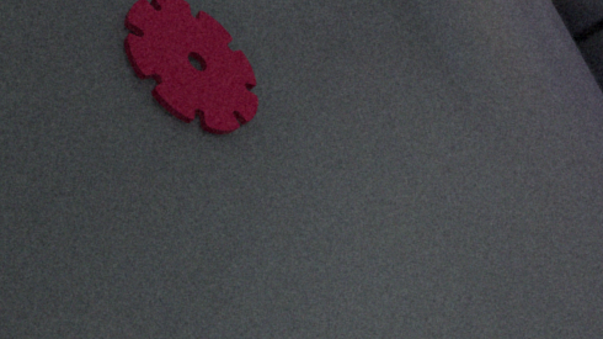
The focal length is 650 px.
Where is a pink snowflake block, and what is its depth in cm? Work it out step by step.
Pixel: (156, 38)
Edges: (141, 0), (238, 127)
Span in the image = √((238 − 141)² + (127 − 0)²) = 160 px
Actual span ≈ 3.3 cm
Distance = focal length × actual span ÷ span in the image = 650 × 3.3 ÷ 160 = 13.4 cm
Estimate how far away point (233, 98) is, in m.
0.14
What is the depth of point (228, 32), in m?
0.15
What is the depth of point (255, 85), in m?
0.15
